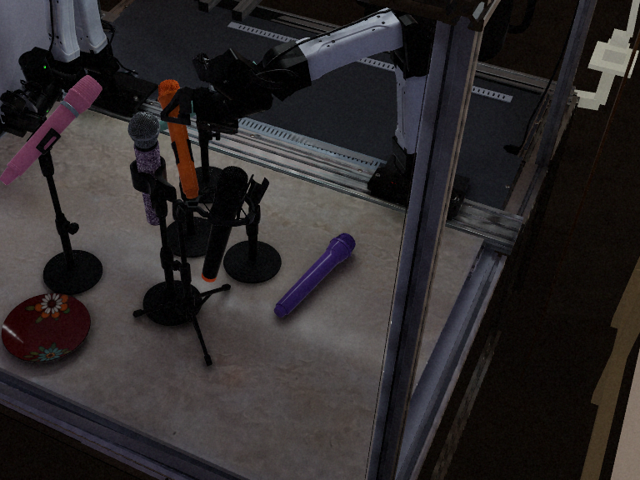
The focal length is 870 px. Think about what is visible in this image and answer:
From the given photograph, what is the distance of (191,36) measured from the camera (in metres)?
2.29

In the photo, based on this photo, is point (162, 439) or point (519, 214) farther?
point (519, 214)

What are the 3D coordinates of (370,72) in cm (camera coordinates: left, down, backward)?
(-12.8, -42.6, -220.6)

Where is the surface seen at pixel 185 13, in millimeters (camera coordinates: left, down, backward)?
(369, -621, -2364)

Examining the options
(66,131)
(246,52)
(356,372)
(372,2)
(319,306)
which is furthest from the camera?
(246,52)

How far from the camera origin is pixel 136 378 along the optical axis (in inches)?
60.09

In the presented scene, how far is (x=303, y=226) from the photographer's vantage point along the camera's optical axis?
5.944ft

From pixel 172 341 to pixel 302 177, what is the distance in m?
0.52

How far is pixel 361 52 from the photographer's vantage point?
1523mm

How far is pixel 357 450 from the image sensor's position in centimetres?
144.5

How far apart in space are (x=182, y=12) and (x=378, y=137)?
0.73 meters

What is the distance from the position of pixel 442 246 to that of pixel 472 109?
1.569ft

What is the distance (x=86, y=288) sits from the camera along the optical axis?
5.450 ft

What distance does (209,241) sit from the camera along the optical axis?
1.48 metres

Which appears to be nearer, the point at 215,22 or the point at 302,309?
the point at 302,309

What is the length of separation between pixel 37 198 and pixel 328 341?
0.72 metres

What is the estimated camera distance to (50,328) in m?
1.59
